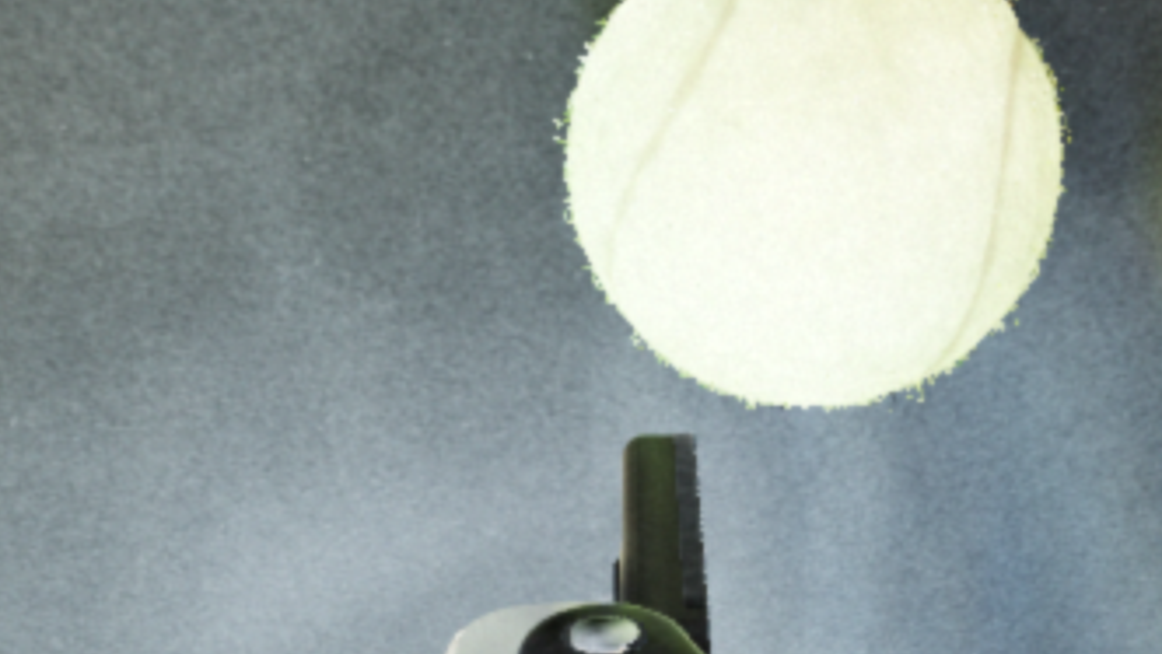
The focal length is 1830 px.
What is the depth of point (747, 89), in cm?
22.4
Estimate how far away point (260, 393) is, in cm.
32.2
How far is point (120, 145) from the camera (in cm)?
28.7
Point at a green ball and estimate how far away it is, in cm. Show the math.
Pixel: (817, 211)
Opposite edges: (567, 155), (1059, 155)
Size in the image = 1059 - 567 = 492 px
Actual size ≈ 6.5 cm
Distance = focal length × actual size / size in the image = 1830 × 6.5 / 492 = 24.2 cm
